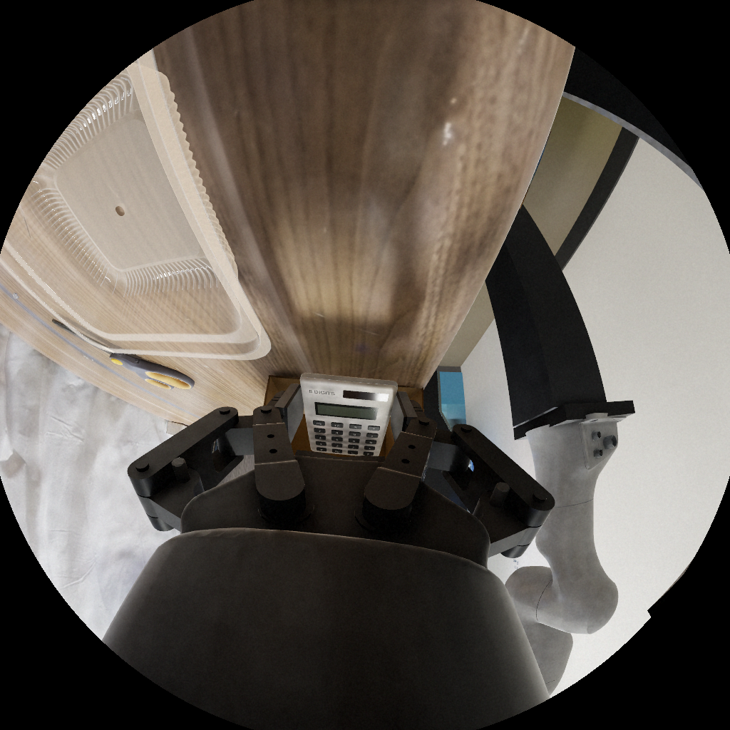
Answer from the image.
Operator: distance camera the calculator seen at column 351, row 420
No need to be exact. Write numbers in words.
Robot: sixteen centimetres
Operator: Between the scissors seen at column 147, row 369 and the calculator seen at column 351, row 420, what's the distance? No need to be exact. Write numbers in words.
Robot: twenty-five centimetres
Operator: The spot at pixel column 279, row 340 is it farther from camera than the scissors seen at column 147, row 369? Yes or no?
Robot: no
